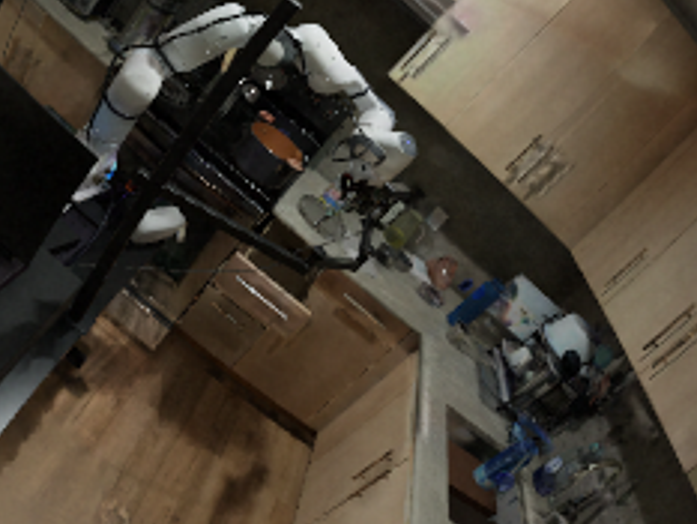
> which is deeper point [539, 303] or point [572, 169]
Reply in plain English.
Point [539, 303] is the more distant one.
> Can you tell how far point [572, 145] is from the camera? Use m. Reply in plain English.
1.95 m.
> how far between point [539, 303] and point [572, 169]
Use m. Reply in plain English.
I get 0.64 m.
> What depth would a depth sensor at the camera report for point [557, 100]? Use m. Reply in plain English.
I'd estimate 1.89 m.
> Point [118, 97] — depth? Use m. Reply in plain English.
Somewhere near 1.14 m.
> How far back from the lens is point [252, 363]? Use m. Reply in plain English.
It's about 2.25 m away.
